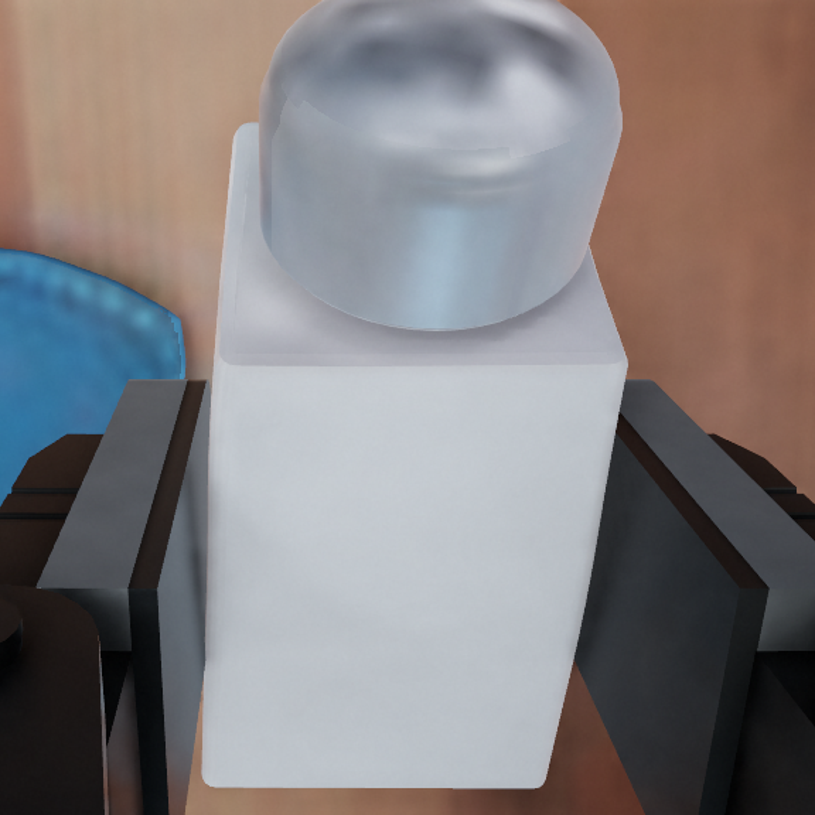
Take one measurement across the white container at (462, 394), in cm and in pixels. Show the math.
Real span ≈ 2.6 cm
Opposite edges: (212, 389), (620, 398)
Span in the image = √((620 − 212)² + (398 − 389)²) = 408 px
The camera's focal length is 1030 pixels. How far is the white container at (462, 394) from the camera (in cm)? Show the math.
Depth = focal length × real span ÷ span in the image = 1030 × 2.6 ÷ 408 = 6.6 cm
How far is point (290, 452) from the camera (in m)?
0.069
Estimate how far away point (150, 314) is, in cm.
14.6
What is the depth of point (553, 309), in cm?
6.7
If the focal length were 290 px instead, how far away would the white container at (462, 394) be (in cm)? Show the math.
Depth = focal length × real span ÷ span in the image = 290 × 2.6 ÷ 408 = 1.8 cm
